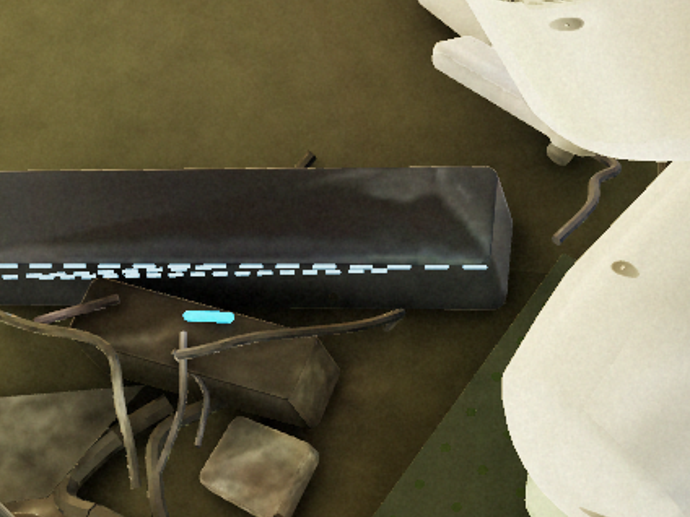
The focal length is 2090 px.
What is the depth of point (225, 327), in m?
1.211
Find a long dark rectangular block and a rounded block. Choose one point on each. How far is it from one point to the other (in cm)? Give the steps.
Long dark rectangular block: at (253, 260), depth ≈ 121.3 cm
Rounded block: at (274, 467), depth ≈ 119.0 cm
Gap in the image plane ≈ 11.7 cm
Depth gap = 121.3 - 119.0 = 2.3 cm
Distance = √(gap in the image plane² + depth gap²) = √(11.7² + 2.3²) = 11.9 cm
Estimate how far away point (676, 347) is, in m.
0.715
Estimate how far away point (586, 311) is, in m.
0.736
